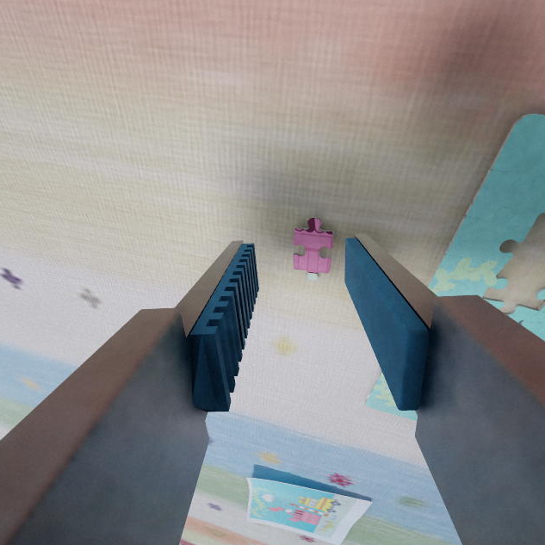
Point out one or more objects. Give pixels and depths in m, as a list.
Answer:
- cartoon picture sheet (339,514): 0.269 m

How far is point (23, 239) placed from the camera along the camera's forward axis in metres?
0.154

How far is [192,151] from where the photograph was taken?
0.323 ft

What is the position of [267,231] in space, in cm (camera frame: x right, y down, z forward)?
(-0.2, -1.8, 11.0)

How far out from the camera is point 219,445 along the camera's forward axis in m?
0.250

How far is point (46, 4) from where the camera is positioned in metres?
0.083

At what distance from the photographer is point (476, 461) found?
0.029 m

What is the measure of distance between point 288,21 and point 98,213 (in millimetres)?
112

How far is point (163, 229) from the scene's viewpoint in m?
0.124

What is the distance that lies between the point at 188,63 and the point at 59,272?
14.2 centimetres

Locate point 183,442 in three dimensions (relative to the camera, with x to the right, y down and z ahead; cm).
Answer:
(-1.2, 2.3, 3.9)

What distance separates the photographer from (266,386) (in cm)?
17.7

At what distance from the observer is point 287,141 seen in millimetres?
88

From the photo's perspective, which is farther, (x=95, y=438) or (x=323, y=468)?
(x=323, y=468)

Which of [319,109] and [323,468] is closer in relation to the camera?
[319,109]

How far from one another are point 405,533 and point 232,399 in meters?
0.224

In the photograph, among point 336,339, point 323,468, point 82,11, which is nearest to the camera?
point 82,11

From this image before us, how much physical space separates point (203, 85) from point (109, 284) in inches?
4.74
